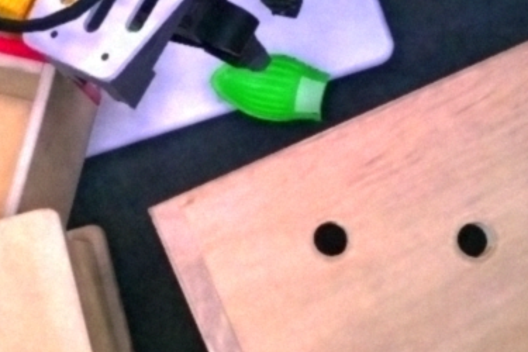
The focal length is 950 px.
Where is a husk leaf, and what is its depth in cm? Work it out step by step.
Pixel: (287, 100)
Edge pixels: (212, 74), (322, 97)
Span in pixels = sqrt((322 - 212)**2 + (97 - 74)**2) = 112 px
Real span ~ 5.5 cm
Depth = focal length * real span / span in pixels = 950 * 5.5 / 112 = 46.7 cm
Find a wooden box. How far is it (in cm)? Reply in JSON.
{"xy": [266, 341], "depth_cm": 34.2}
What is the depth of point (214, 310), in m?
0.35
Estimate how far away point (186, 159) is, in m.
0.48
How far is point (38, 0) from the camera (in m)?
0.34
